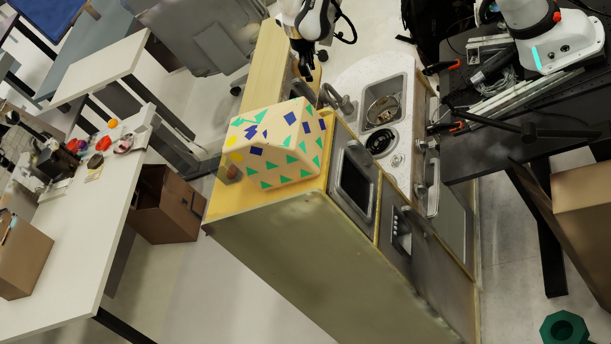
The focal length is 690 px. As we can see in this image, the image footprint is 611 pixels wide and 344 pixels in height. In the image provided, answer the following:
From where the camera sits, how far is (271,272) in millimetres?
1994

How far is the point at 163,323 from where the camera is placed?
3.336 metres

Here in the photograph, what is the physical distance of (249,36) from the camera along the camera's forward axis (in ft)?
11.529

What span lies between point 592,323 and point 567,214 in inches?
27.05

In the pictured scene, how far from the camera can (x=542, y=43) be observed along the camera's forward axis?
178.8cm

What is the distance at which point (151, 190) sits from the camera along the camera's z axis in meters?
3.835

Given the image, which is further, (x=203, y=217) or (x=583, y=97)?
(x=203, y=217)

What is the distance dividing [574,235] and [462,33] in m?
0.809

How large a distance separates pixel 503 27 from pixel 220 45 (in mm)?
1760

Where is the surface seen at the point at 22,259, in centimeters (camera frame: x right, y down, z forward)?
(-123.0, 38.0, 301.6)

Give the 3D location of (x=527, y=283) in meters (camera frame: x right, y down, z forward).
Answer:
(0.759, 0.383, 2.377)

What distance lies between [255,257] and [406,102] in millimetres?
827

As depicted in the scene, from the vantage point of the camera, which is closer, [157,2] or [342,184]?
[342,184]

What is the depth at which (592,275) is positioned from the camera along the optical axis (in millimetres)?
1844

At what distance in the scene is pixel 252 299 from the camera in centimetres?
309.4

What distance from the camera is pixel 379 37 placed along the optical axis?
148.15 inches

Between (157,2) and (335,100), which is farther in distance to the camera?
(157,2)
